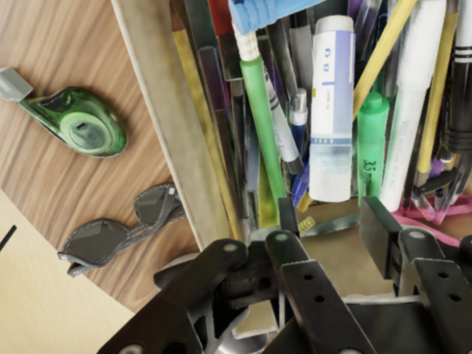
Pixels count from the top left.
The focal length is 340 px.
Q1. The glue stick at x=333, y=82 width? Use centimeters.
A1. Looks like 2.2 centimeters.

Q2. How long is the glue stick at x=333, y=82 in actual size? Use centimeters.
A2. Maybe 9.7 centimeters.

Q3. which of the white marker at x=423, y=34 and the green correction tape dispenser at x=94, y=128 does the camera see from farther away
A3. My answer is the green correction tape dispenser.

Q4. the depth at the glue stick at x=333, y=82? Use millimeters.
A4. Its depth is about 175 millimeters.

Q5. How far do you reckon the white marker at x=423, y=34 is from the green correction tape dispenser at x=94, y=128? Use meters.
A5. Roughly 0.207 meters.

